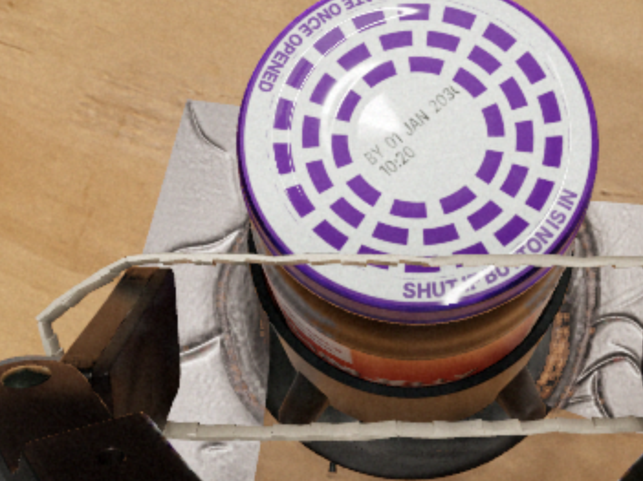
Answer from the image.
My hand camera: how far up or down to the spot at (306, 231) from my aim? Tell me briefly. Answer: Should be 0.9 cm up.
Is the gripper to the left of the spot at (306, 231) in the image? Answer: No
